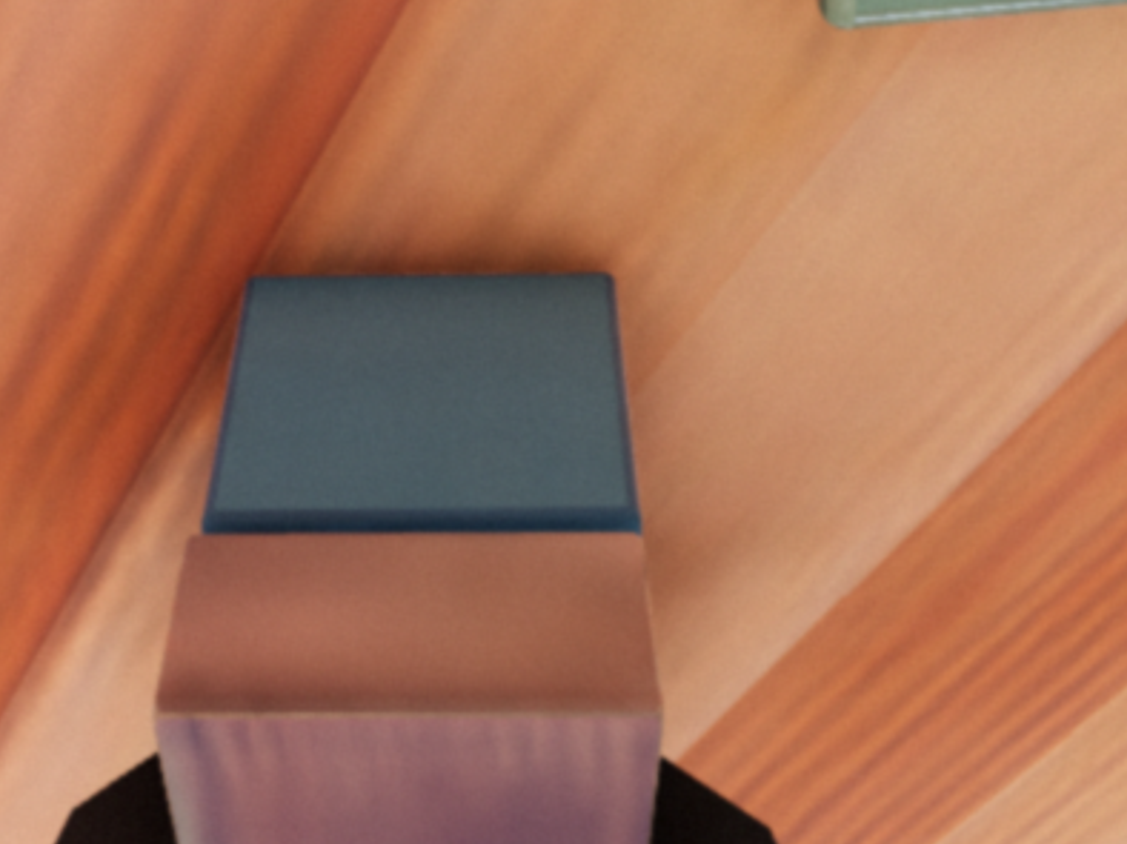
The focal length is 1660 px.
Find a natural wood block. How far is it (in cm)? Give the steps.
Position in the image: (287, 710)
Endpoints: (154, 735), (662, 735)
Size in pixels = 662 - 154 = 508 px
True size ≈ 2.9 cm
Depth = focal length · true size / size in pixels = 1660 · 2.9 / 508 = 9.5 cm
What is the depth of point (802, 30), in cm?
11.4
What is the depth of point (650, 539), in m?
0.146
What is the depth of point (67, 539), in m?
0.146
